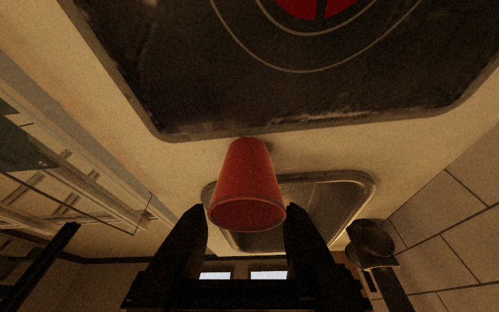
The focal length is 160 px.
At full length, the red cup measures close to 0.057m.
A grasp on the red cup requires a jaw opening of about 0.036m.
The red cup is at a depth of 0.110m.
